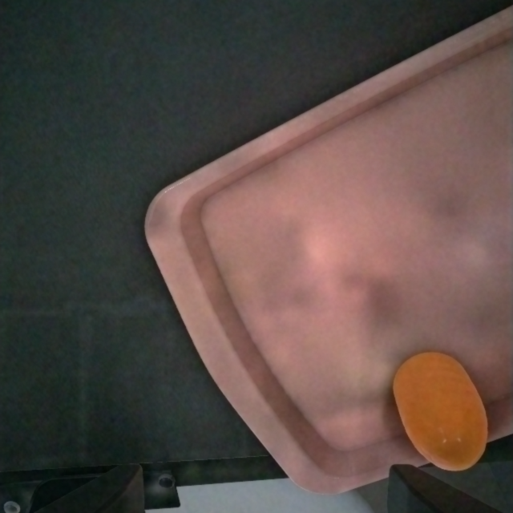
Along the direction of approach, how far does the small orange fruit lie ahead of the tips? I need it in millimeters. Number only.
94

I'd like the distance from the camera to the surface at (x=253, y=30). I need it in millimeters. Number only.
204

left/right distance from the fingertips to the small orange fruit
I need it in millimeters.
right by 68

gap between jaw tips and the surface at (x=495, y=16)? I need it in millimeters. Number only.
155

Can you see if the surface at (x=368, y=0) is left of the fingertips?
No

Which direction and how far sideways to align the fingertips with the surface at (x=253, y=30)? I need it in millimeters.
left by 3

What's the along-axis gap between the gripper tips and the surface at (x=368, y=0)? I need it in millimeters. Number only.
116

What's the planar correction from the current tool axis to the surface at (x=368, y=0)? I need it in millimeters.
right by 35, up by 99

